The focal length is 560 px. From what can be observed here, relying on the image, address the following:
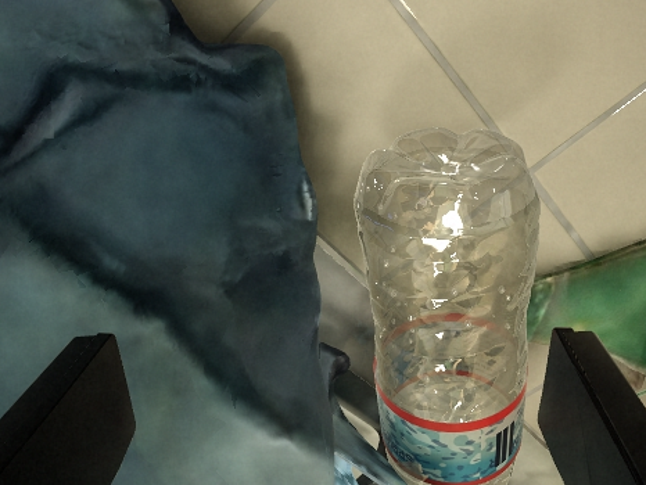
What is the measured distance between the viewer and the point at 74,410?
0.276 ft

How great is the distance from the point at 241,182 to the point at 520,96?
0.105 metres

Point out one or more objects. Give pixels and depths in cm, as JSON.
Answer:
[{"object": "clear plastic bottle", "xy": [456, 293], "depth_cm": 16.9}]

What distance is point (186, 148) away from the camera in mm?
172

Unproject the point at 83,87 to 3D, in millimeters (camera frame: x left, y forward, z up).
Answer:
(66, 162, 43)

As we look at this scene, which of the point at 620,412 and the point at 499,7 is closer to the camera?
the point at 620,412

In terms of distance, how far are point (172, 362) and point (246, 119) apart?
0.253ft

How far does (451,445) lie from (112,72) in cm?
17.1

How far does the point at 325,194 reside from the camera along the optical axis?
0.221m

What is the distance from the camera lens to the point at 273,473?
16.6 cm

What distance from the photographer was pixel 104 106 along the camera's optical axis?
16.3 centimetres

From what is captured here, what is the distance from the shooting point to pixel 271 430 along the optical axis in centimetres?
17.2

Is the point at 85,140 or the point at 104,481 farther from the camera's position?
the point at 85,140

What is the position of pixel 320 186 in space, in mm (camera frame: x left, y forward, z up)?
(1, 219, 22)

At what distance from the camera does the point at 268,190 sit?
7.77 inches

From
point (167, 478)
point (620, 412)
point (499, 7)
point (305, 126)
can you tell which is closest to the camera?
point (620, 412)

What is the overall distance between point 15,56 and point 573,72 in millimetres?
178

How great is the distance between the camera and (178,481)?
0.159m
